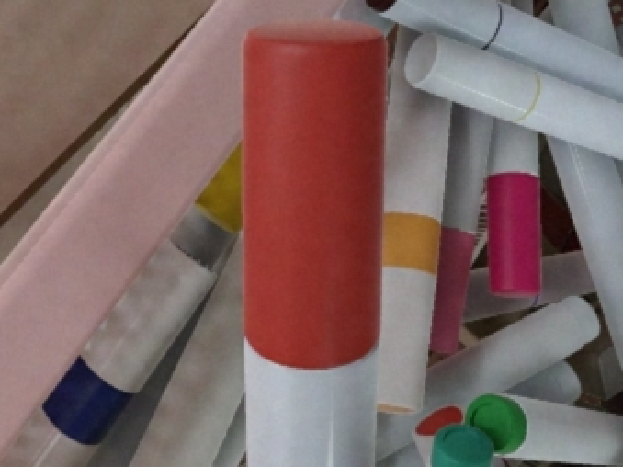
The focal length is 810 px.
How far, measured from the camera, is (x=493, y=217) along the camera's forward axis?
211 millimetres

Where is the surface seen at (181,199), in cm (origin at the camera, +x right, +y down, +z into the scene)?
(-2.0, -0.6, 12.6)

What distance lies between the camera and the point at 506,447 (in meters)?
0.179

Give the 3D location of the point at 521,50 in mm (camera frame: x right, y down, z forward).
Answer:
(50, -44, 193)

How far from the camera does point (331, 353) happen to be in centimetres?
7.7

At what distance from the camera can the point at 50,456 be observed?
16.2 centimetres

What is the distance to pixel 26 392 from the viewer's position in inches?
4.62

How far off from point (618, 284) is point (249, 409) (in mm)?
162

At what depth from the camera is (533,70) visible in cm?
19.5

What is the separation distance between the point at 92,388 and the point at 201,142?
64 millimetres

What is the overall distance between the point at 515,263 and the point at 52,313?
12.5cm

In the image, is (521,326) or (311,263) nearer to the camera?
(311,263)

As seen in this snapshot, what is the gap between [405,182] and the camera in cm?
18.6

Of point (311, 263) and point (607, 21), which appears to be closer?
point (311, 263)

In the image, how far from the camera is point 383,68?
6.9 centimetres

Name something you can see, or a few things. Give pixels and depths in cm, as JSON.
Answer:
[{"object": "white marker", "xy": [302, 383], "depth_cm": 7.8}]

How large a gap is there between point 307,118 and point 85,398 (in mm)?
114
